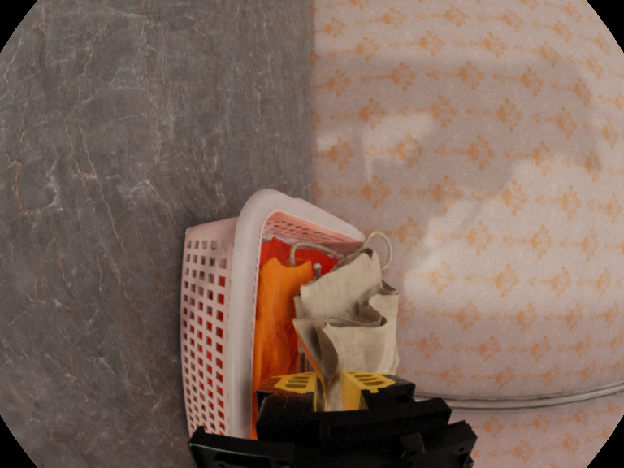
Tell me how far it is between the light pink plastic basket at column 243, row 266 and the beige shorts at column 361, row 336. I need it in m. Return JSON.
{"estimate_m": 0.132}

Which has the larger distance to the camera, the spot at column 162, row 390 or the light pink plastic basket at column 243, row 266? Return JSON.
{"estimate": "spot at column 162, row 390"}

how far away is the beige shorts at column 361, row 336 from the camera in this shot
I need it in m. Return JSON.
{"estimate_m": 0.199}

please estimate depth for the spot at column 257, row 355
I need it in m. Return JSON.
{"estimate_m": 0.129}

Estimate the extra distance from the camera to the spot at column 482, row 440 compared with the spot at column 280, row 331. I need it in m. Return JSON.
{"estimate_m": 0.102}

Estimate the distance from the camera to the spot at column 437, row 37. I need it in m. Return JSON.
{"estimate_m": 0.314}

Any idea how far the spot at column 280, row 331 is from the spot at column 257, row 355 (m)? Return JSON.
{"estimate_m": 0.044}

